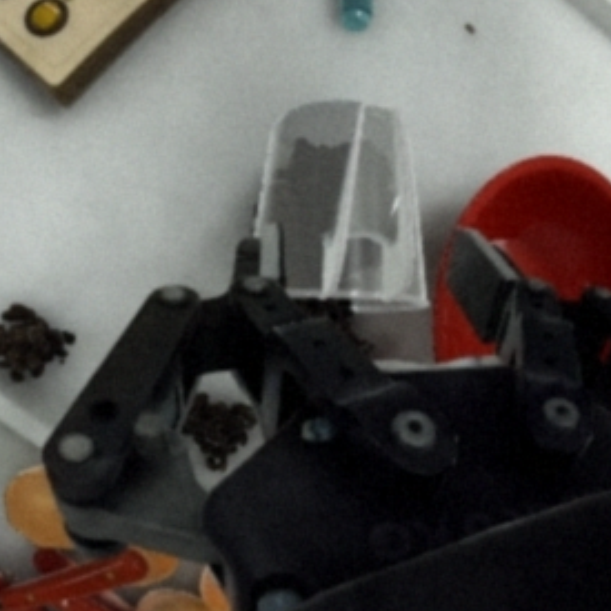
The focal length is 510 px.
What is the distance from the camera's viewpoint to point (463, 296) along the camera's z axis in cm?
15.7

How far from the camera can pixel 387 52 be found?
0.28 metres

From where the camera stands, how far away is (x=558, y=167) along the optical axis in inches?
9.62

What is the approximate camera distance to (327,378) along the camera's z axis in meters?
0.09

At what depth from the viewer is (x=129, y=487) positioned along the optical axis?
77 mm

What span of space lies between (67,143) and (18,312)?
90 millimetres

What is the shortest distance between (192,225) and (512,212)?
7.17 inches

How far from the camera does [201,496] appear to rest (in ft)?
0.26

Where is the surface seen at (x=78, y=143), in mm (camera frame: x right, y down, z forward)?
(-116, -79, 234)

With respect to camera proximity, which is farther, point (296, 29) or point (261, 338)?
point (296, 29)

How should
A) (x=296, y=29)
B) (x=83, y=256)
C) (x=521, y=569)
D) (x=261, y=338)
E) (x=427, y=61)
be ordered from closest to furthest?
(x=521, y=569)
(x=261, y=338)
(x=83, y=256)
(x=296, y=29)
(x=427, y=61)

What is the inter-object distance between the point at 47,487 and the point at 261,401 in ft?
0.63

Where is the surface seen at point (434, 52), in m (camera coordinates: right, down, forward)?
(0.084, -0.153, 0.285)

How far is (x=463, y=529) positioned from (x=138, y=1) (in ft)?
0.82

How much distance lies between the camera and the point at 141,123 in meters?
0.24

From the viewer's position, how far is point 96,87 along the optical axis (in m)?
0.23

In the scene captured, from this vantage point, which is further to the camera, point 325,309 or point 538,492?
point 325,309
